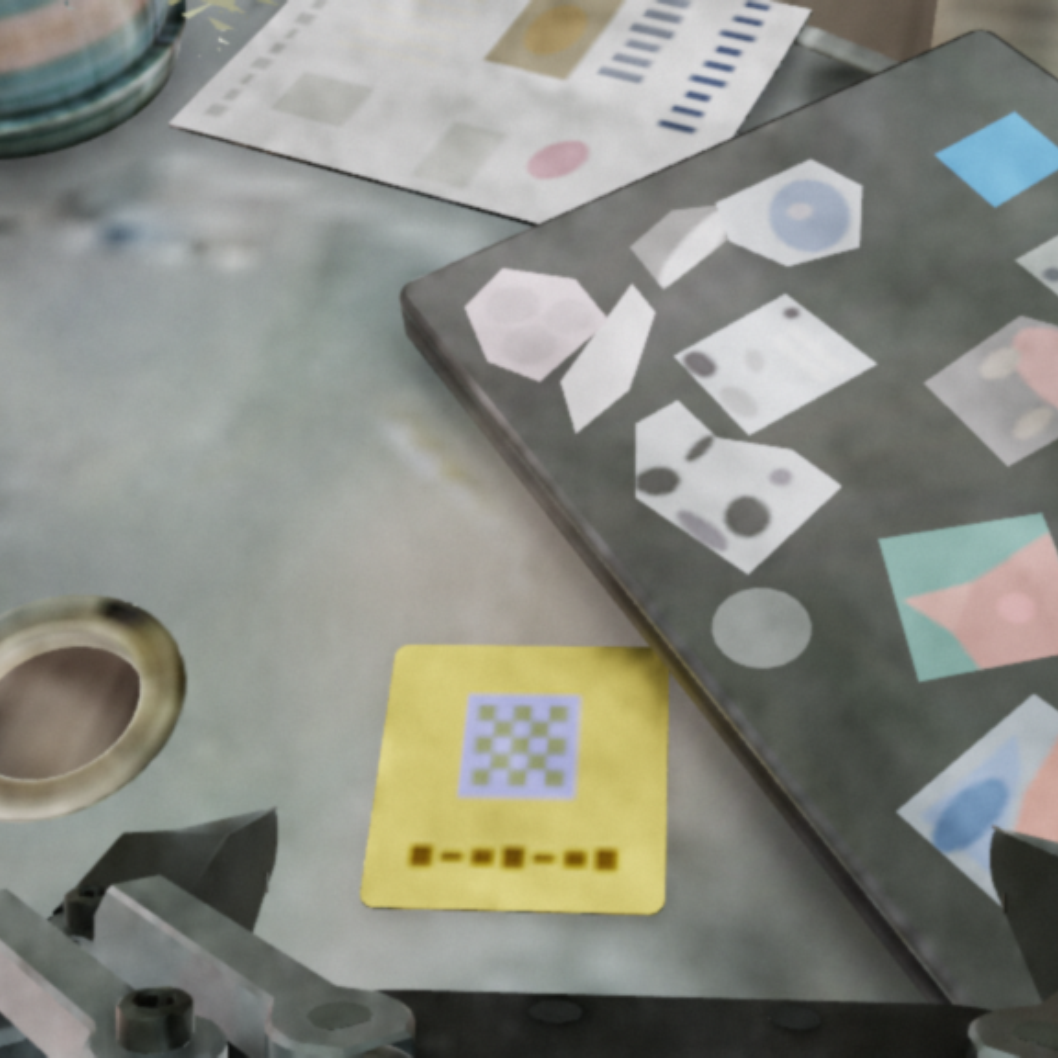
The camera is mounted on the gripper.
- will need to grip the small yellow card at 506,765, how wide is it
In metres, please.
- 0.078 metres.
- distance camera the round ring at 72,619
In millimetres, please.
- 482 millimetres.
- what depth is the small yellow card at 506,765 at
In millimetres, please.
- 441 millimetres.
